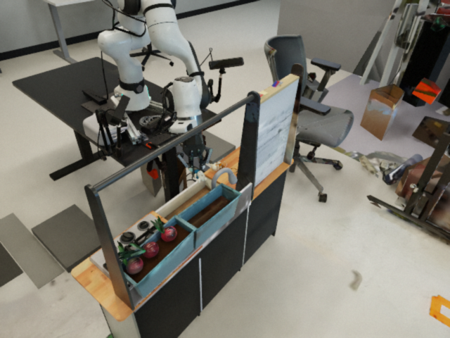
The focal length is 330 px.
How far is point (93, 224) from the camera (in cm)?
206.6
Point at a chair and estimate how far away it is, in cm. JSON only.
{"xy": [279, 51], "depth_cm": 217.0}
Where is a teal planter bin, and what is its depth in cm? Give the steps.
Pixel: (214, 212)
Endpoints: (193, 226), (240, 192)
Size in the image = √((240 - 193)² + (226 - 192)²) = 58 px
Real size ≈ 22.8 cm
Depth = focal length × real size / size in the image = 330 × 22.8 / 58 = 129.7 cm
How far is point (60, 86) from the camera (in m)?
2.036
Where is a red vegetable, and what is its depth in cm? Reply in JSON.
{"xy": [152, 251], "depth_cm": 106.3}
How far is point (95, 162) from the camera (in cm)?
262.9
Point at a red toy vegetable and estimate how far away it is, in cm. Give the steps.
Pixel: (166, 232)
Endpoints: (157, 216), (173, 240)
Size in the image = √((173 - 157)² + (240 - 216)²) = 29 px
Real size ≈ 9.3 cm
Depth = focal length × real size / size in the image = 330 × 9.3 / 29 = 105.8 cm
